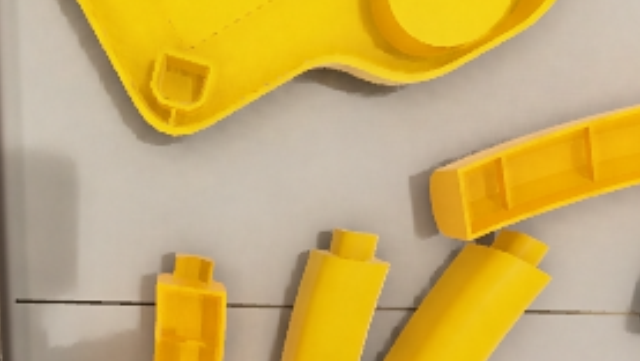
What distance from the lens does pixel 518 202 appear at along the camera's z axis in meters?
0.167

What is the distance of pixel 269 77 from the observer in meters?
0.147

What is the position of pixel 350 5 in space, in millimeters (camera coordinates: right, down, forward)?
(4, -47, 155)

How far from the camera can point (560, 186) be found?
6.75 inches

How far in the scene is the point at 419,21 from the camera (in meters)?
0.149

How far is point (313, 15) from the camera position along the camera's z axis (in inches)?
5.97

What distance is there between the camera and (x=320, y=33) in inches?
6.00

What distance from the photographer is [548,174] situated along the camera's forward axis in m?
0.174

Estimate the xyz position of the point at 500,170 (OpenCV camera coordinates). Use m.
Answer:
(0.048, 0.000, 0.164)

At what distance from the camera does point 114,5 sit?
0.135m

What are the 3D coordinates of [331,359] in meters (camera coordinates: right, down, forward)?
(0.002, 0.052, 0.139)

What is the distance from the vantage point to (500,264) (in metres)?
0.154
